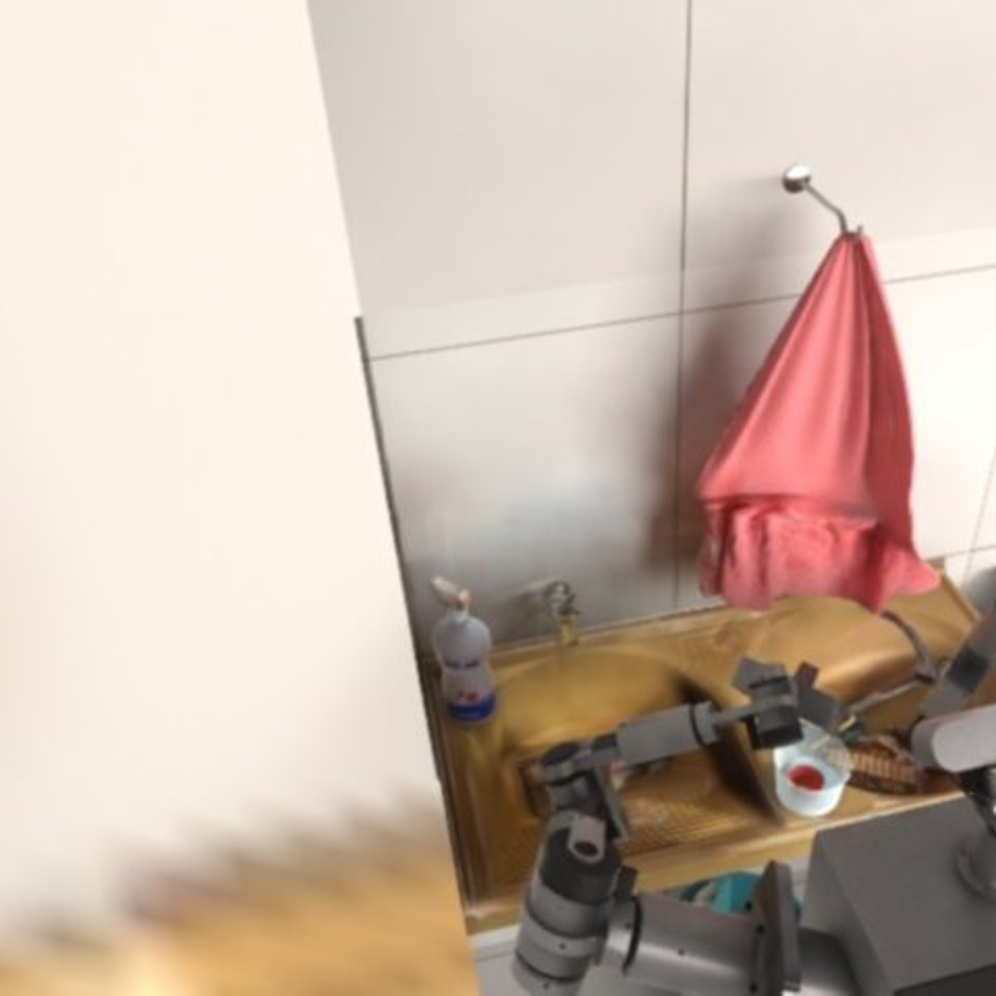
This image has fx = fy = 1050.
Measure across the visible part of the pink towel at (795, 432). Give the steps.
True size ≈ 26.6 cm
Edges: (716, 446), (912, 414)
Apparent size = √((912 - 716)² + (446 - 414)²) = 199 px
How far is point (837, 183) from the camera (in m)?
1.436
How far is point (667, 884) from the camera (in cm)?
148.1
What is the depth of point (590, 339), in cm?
148.8
